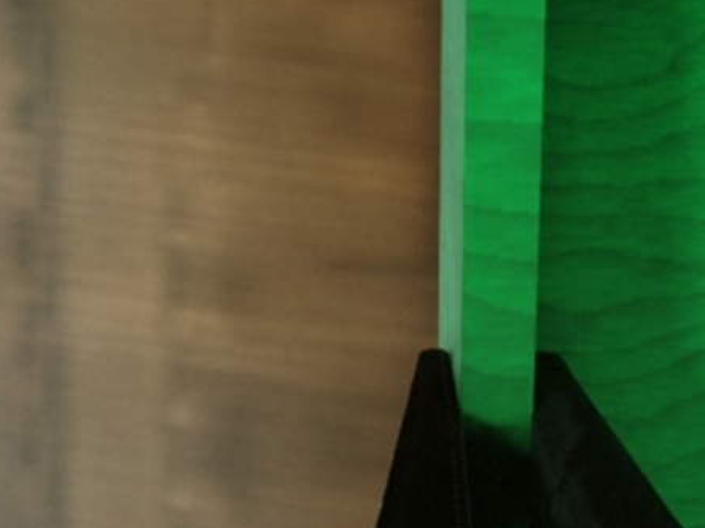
Am I right that the surface at [19, 406] is closer to the camera than the surface at [654, 293], or not? Reply YES or NO. -> NO
What's the range from the camera to the surface at [252, 457]? I need it in centimeters. -> 14
For this image, determine the depth of the surface at [553, 228]. I need it in centimeters. -> 12
Please tell me the depth of the surface at [319, 75] as seen from the camera. I need it in centimeters. -> 13
What's the distance to the surface at [400, 283] from the camera position? I need it in centimeters. -> 13
Need depth of the surface at [110, 113] from the camera. I need it in centimeters. -> 13
How far are the surface at [110, 113] and the surface at [400, 283] from each other? I need it in centimeters. -> 5
